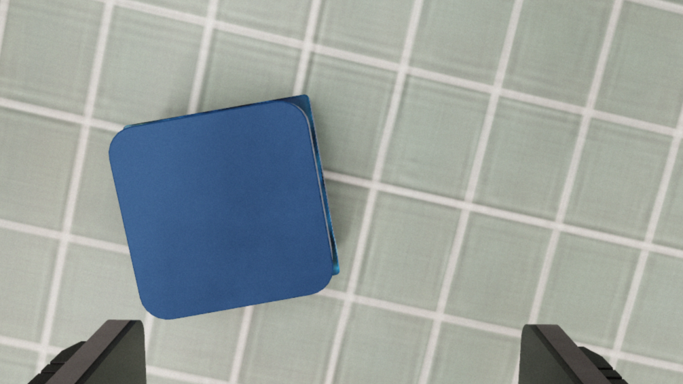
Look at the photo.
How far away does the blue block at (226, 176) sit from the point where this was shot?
19.2 cm.
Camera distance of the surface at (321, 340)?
26.3 cm.
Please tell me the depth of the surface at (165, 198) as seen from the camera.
19.2 cm.
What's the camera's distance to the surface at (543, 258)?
26.1 cm.
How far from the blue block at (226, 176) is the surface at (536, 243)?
13.6 cm.
